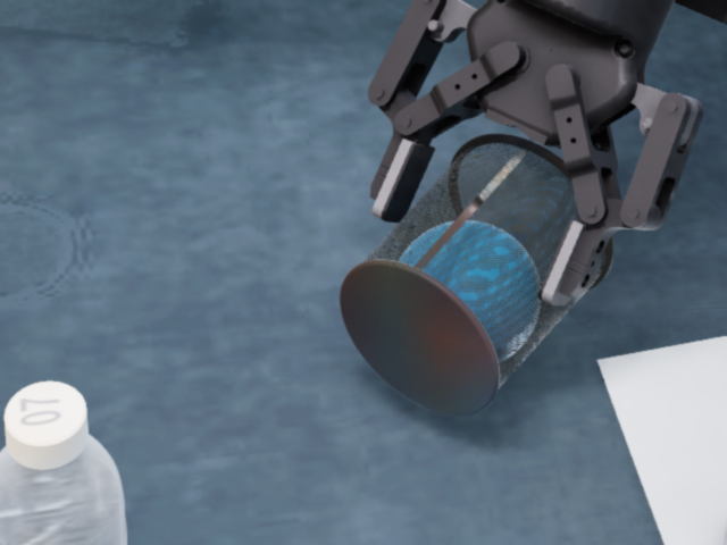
Query: Straight-line distance, the black mesh cup at pixel (461, 367) to pixel (515, 64) in cm?
Result: approximately 13.3 centimeters
Query: How much distance lies between pixel (711, 459) and pixel (415, 248), point to point in cm?
Result: approximately 16.4 centimeters
Query: Range to pixel (415, 248) in cm?
Result: approximately 100.0 centimeters
